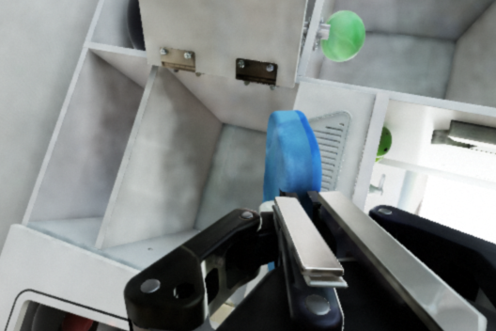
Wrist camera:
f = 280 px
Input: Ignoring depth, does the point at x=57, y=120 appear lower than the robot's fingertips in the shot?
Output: no
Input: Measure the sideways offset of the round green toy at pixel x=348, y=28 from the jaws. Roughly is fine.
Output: 4 inches right
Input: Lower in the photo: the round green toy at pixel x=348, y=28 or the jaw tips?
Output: the jaw tips
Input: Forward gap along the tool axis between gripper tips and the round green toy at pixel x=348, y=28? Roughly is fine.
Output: 10 inches
